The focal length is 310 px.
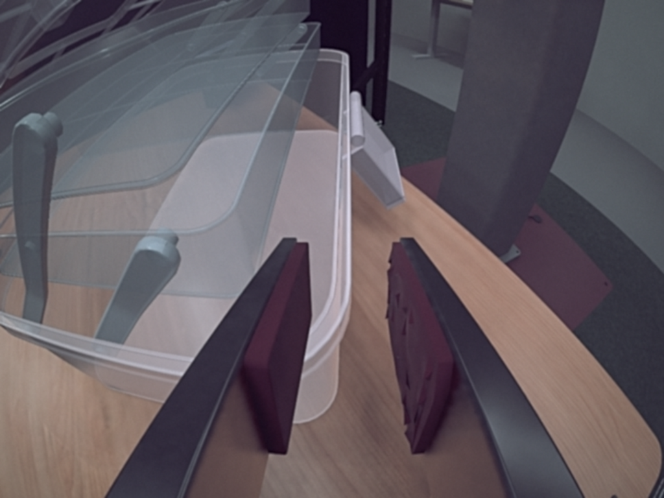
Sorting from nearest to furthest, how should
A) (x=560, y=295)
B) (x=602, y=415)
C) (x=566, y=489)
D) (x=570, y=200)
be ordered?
(x=566, y=489), (x=602, y=415), (x=560, y=295), (x=570, y=200)

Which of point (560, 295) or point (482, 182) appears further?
point (560, 295)

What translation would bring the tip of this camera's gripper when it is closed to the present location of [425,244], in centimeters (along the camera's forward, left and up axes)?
(15.8, -6.9, 1.2)

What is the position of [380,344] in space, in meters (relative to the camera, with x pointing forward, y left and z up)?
(0.183, -0.030, -0.059)

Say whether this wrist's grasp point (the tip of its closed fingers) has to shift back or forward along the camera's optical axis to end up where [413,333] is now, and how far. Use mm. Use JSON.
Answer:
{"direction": "back", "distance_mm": 31}

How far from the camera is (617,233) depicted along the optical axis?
3.485ft

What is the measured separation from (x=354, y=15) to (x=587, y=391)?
1787mm

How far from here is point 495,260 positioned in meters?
0.221

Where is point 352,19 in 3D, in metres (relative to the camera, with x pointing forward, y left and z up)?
(1.338, -0.109, 1.229)

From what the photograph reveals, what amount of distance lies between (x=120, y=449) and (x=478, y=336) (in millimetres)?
213

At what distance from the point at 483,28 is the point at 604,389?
0.425m

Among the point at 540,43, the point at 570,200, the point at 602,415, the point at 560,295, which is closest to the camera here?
the point at 602,415

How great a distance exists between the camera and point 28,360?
16.3cm

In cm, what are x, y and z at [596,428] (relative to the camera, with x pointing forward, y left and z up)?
(12.6, -17.5, -11.9)

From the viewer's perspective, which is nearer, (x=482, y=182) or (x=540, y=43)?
(x=540, y=43)

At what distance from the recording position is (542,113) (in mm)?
308

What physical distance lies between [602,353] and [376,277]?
105.4 cm

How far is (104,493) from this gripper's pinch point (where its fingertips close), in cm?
20.6

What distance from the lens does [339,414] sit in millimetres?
156

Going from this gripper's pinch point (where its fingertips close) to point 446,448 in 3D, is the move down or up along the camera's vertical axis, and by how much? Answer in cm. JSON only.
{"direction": "down", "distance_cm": 1.7}

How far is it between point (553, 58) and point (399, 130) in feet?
4.603

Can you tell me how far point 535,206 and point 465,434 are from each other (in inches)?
34.07

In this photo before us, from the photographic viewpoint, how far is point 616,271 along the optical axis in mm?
919

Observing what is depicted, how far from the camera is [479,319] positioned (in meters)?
0.190

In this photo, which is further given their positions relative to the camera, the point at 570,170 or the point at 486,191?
the point at 570,170

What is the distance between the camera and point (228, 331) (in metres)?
0.038

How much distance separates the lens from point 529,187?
42.8 centimetres
